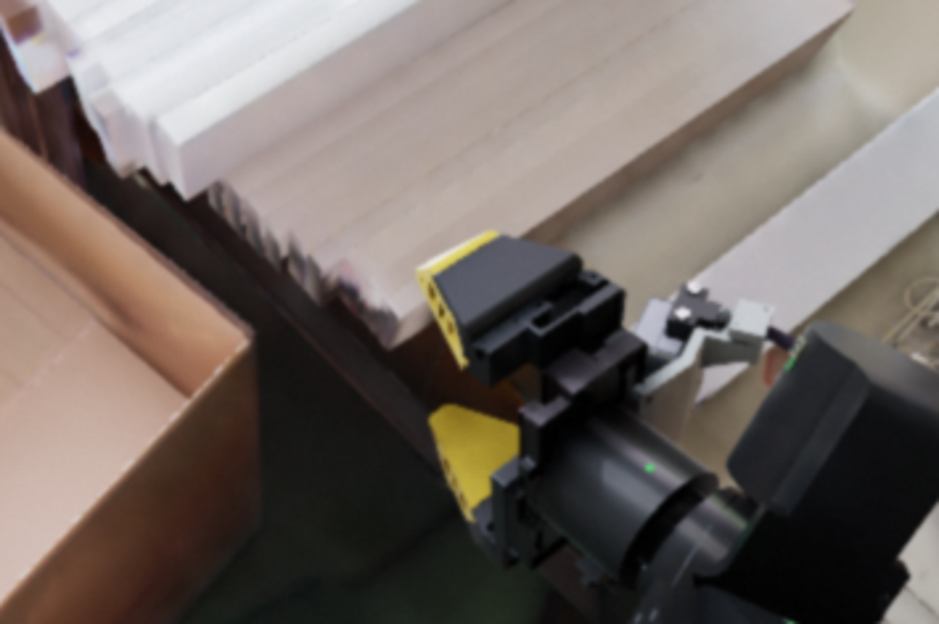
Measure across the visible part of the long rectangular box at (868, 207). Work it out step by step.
Actual span ~ 5.2 cm
Opposite edges: (836, 166), (896, 243)
Span in pixels = sqrt((896 - 836)**2 + (243 - 166)**2) = 98 px
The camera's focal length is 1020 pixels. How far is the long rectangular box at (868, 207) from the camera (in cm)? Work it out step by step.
Distance from the camera = focal length * actual span / span in pixels = 1020 * 5.2 / 98 = 54.1 cm
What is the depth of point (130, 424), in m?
0.825
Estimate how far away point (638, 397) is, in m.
0.415
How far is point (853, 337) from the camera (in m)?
0.355
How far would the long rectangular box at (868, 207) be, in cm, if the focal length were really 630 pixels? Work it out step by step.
Distance from the camera = focal length * actual span / span in pixels = 630 * 5.2 / 98 = 33.4 cm
